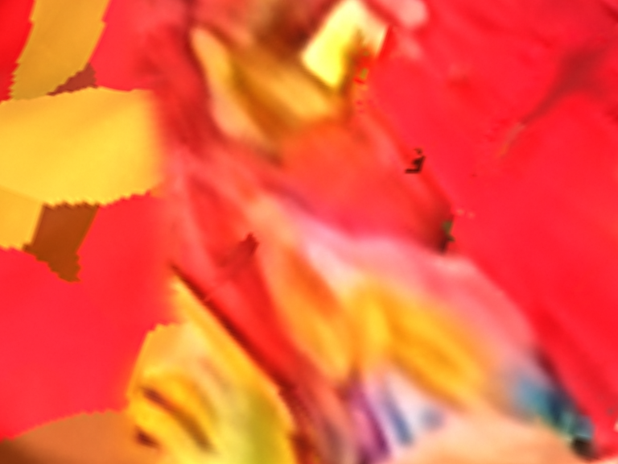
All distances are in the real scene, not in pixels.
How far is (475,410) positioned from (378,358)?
0.02m

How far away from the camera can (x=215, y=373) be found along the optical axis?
1.015ft

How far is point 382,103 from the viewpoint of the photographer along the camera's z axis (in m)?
0.34

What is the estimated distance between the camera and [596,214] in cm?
30.5

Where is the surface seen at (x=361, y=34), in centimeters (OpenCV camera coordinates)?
(1.3, -4.9, 34.8)

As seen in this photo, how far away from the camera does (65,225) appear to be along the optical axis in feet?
1.08

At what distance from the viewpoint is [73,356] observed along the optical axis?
312 mm

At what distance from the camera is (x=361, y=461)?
0.30 metres

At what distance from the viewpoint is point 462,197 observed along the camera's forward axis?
0.32 metres

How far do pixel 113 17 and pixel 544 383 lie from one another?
0.14 metres

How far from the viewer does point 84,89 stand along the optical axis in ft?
1.13

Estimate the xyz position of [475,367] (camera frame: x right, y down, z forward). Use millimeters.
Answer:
(36, 29, 303)

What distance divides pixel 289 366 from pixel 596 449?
0.07 meters

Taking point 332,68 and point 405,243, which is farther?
point 332,68

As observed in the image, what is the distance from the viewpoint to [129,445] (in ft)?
1.02

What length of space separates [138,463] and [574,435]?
0.312 ft

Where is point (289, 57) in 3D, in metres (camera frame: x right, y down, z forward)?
(-0.005, -0.043, 0.345)

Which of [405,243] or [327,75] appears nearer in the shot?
[405,243]

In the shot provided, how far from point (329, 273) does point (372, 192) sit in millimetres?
23

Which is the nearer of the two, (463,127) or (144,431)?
(144,431)

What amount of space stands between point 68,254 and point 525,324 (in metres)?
0.11
